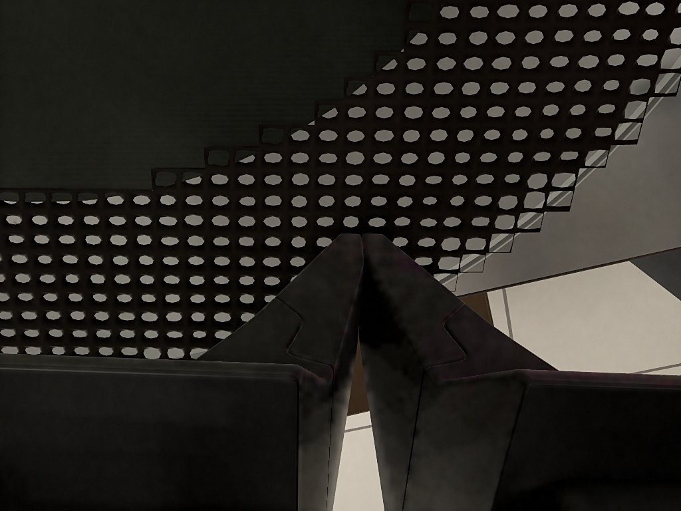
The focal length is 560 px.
Query: distance camera the black mesh disc at x=120, y=88
Report lengths in centimeters.
Result: ~10.2 cm
Query: distance camera point x=413, y=321
Report lengths in centimeters.
Result: ~7.2 cm
Query: distance camera point x=391, y=422
Report lengths in centimeters.
Result: ~7.9 cm
Query: distance camera point x=576, y=30
Report lengths in centimeters.
Result: ~9.8 cm
Query: distance camera point x=38, y=372
Report lengths in centimeters.
Result: ~3.6 cm
Query: distance camera point x=592, y=144
Report lengths in centimeters.
Result: ~10.5 cm
Query: How far from the camera would you say point x=412, y=384 is (centimeters)?
Result: ~6.7 cm
Query: What's the distance from my viewpoint to point x=292, y=448 (centimeters)?
Result: ~4.0 cm
